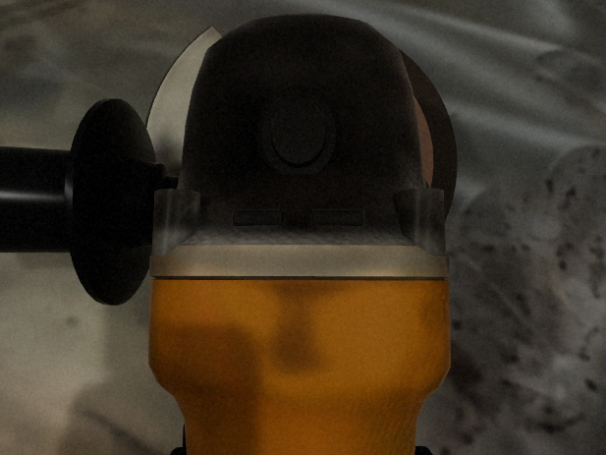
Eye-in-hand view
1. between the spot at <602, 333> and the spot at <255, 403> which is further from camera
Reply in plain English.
For the spot at <602, 333> versus the spot at <255, 403>, the deeper object is the spot at <602, 333>.
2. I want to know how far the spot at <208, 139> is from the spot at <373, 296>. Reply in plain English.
The segment joining the spot at <208, 139> and the spot at <373, 296> has a length of 5.3 centimeters.
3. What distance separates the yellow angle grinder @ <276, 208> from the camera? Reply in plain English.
From the lens, the yellow angle grinder @ <276, 208> is about 8.9 centimeters away.
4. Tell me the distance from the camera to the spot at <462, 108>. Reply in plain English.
In camera coordinates, the spot at <462, 108> has a depth of 23.2 centimeters.
